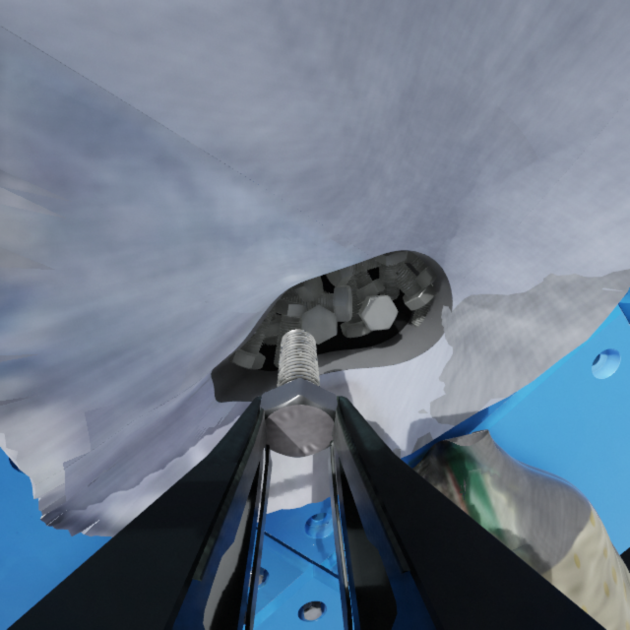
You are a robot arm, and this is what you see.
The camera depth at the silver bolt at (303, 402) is 8.2 cm.
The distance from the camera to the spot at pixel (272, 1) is 7.1 cm.
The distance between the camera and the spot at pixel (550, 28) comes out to 7.8 cm.
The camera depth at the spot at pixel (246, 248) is 11.0 cm.
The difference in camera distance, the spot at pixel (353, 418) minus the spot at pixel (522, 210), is -4.1 cm.
